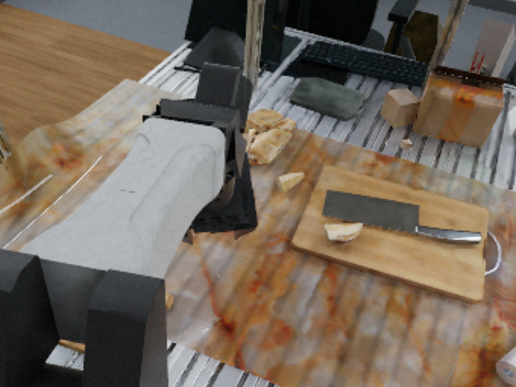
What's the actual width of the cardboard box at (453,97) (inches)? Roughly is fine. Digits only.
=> 6
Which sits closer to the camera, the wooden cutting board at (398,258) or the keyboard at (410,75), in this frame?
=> wooden cutting board
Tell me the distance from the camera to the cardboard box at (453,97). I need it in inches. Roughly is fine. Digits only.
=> 39
